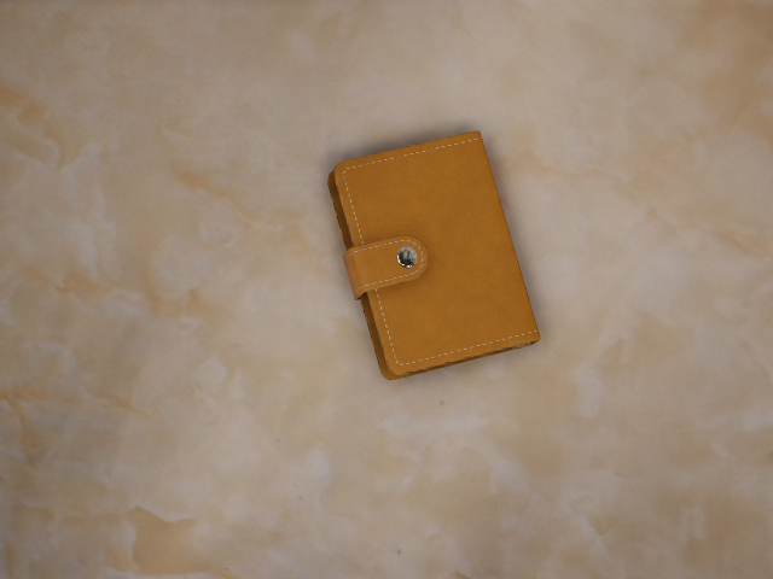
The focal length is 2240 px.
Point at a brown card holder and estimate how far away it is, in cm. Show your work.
Pixel: (461, 252)
Endpoints: (398, 148), (459, 363)
Span in pixels = √((459 − 398)² + (363 − 148)²) = 223 px
Actual span ≈ 10.4 cm
Distance = focal length × actual span / span in pixels = 2240 × 10.4 / 223 = 104.5 cm
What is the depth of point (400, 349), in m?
1.026
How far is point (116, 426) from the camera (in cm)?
101.0
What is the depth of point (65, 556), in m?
0.994
